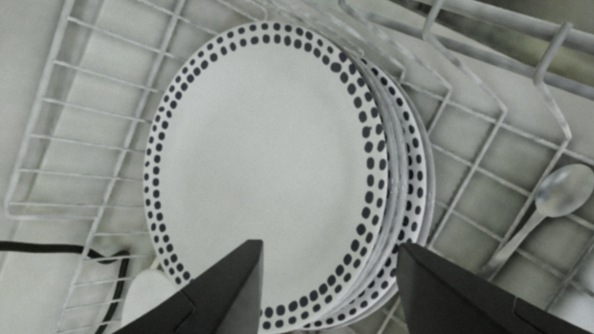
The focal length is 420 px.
<question>How much distance lies between the white patterned plate located at column 270, row 170 and the metal spoon located at column 565, row 185, point to point?</question>
<answer>Looks like 21.9cm.</answer>
<question>From point column 318, row 122, how far is point column 584, row 49?</question>
<answer>Looks like 21.6cm.</answer>
<question>Depth check: is the white patterned plate located at column 270, row 170 in front of the metal spoon located at column 565, row 185 from the camera's point of view?</question>
<answer>No.</answer>
<question>Figure out whether point column 584, row 49 or point column 48, row 293 is nearer the camera.</question>
<answer>That would be point column 584, row 49.</answer>
<question>What's the range from the camera to point column 274, row 245?</question>
<answer>Estimated at 35.5cm.</answer>
<question>What's the camera depth reading for point column 79, row 182?</question>
<answer>Around 46.6cm.</answer>
